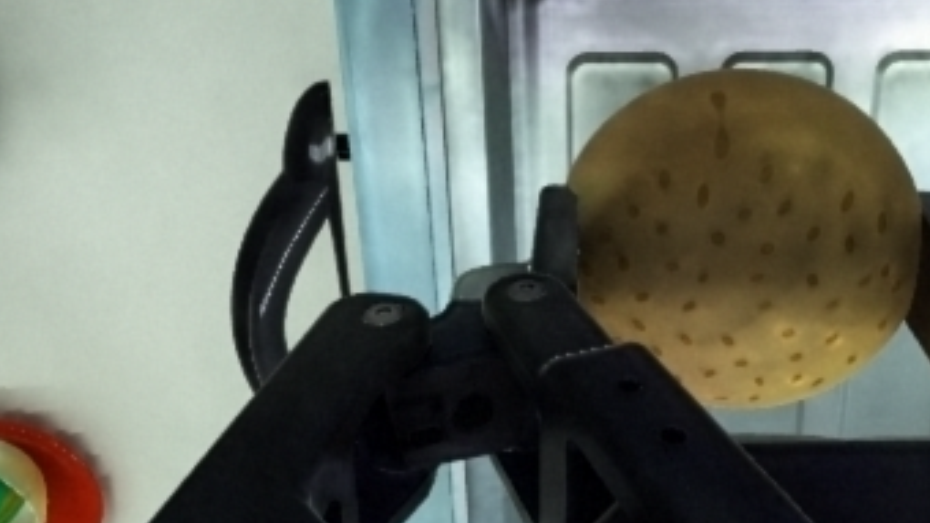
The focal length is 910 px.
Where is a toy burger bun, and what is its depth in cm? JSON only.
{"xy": [720, 220], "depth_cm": 14.6}
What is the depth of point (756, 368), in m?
0.157
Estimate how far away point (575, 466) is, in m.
0.099
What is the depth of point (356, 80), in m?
0.201
